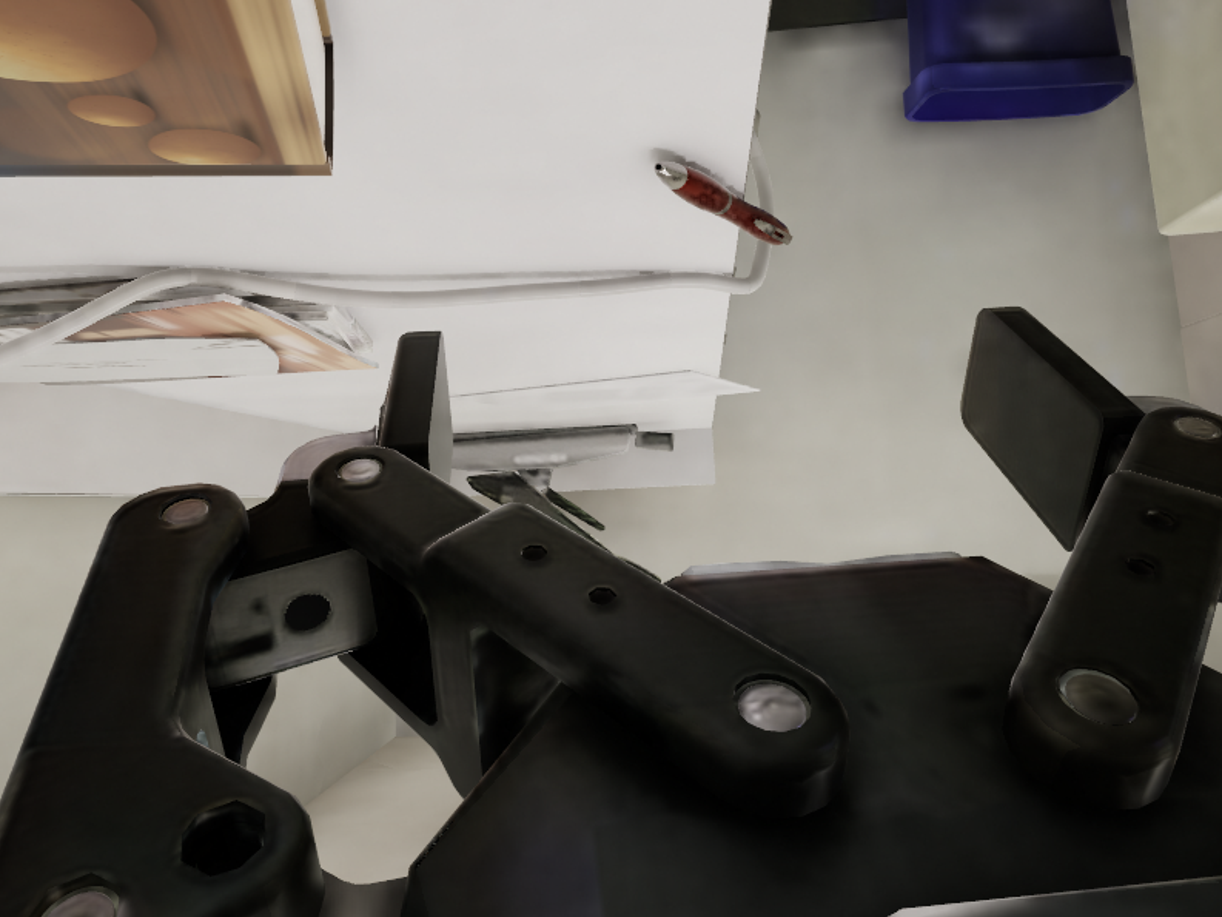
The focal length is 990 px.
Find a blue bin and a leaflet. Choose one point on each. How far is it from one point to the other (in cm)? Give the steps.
Blue bin: pixel (973, 20), depth ≈ 167.8 cm
Leaflet: pixel (0, 296), depth ≈ 54.0 cm
Difference across the image ≈ 112.2 cm
Depth difference = 167.8 − 54.0 = 113.8 cm
Total distance = √(difference across the image² + depth difference²) = √(112.2² + 113.8²) = 159.8 cm
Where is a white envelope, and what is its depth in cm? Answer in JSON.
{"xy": [208, 362], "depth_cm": 64.8}
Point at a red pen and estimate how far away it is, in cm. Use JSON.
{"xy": [678, 174], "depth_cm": 37.3}
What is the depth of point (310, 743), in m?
1.413
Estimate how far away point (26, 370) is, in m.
0.642
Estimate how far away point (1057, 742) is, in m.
0.073
